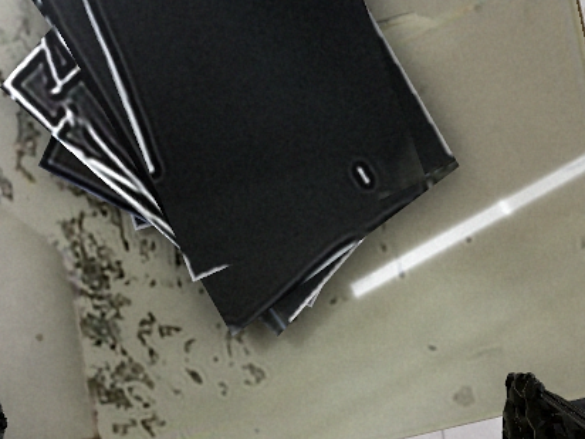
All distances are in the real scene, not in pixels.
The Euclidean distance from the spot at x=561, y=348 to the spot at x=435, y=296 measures 5 centimetres.
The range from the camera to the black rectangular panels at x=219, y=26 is 16 centimetres.
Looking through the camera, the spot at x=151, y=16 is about 16 centimetres away.
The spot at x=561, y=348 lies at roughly 18 centimetres from the camera.
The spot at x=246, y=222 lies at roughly 16 centimetres from the camera.
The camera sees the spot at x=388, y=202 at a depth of 16 centimetres.
